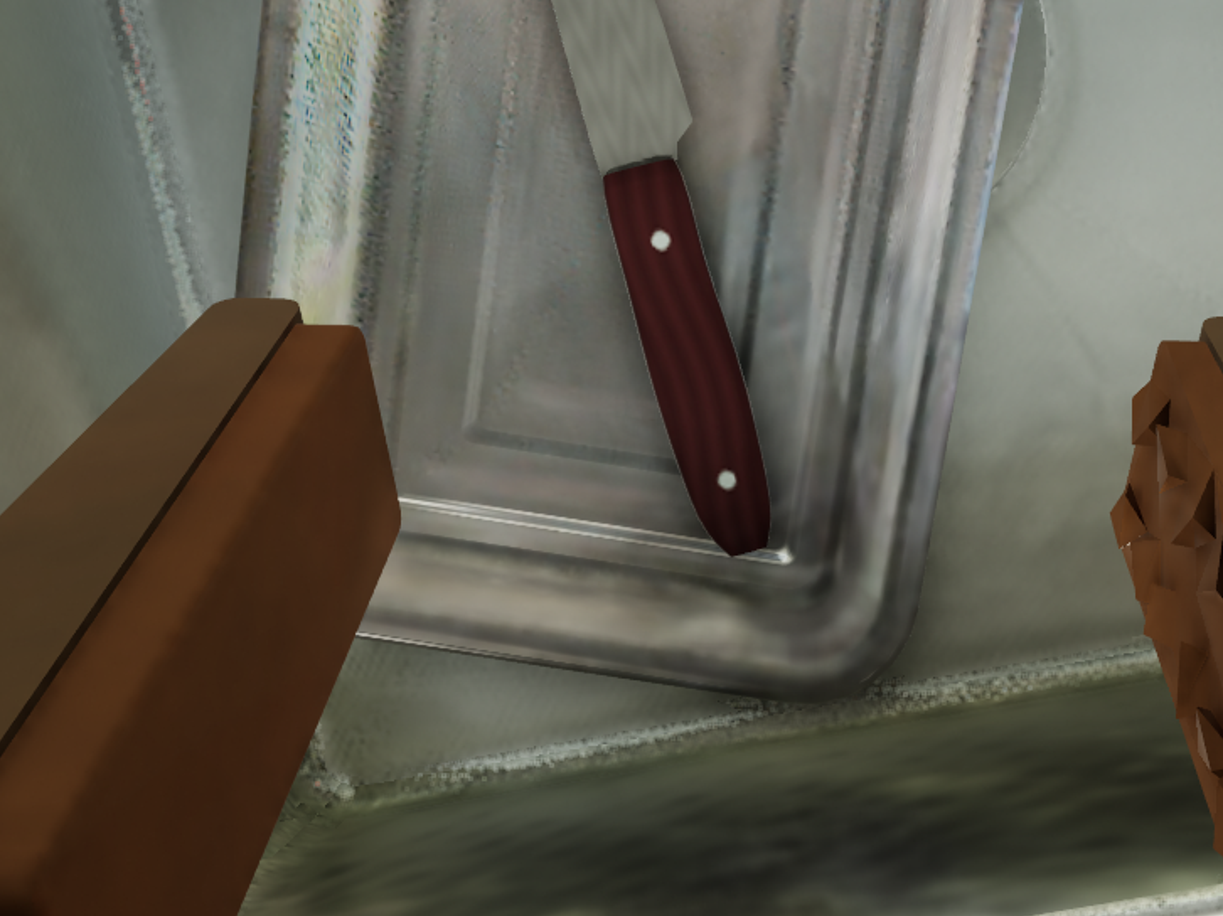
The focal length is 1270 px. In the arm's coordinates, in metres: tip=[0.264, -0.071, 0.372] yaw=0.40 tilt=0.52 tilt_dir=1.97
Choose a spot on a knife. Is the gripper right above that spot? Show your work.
Knife: pixel (672, 283)
Spot straight below the gripper: (778, 402)
Offset right in the image ≈ -0.031 m
Offset up in the image ≈ 0.034 m
Image right, in the arm's axes = (cos(yaw), sin(yaw)) = (cos(0.40), sin(0.40)) = (0.921, 0.389)
Image up, in the arm's axes = (-sin(yaw), cos(yaw)) = (-0.389, 0.921)
Move = offset right · image right + offset up · image up = -0.031 · (0.921, 0.389) + 0.034 · (-0.389, 0.921) = (-0.042, 0.019) m
New position = tip + move = (0.264, -0.071) + (-0.042, 0.019) = (0.222, -0.052) m
Distance to move = √((-0.042)² + 0.019²) = 0.046 m
Lined up (within 0.02 m)? 0.046 ≥ 0.02, so no
